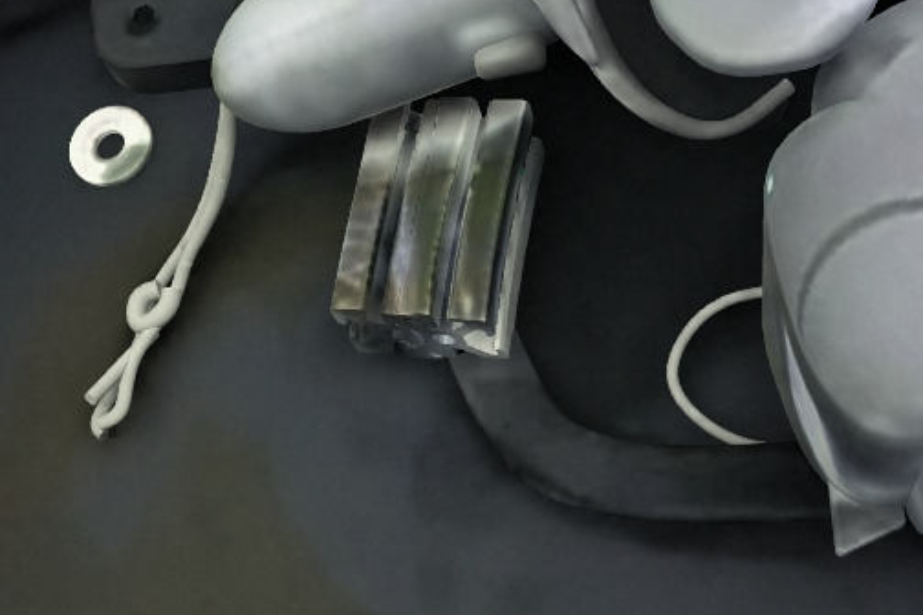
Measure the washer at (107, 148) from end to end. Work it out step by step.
Actual size: about 1.9 cm
Opposite edges: (80, 176), (141, 115)
Apparent size = sqrt((141 - 80)^2 + (176 - 115)^2) = 86 px
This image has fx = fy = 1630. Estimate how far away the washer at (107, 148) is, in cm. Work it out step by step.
Depth = focal length * actual size / apparent size = 1630 * 1.9 / 86 = 36.0 cm
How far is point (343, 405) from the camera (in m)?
0.336
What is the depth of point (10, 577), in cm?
34.2
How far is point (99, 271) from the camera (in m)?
0.359
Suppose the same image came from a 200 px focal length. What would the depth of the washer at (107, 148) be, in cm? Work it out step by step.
Depth = focal length * actual size / apparent size = 200 * 1.9 / 86 = 4.4 cm
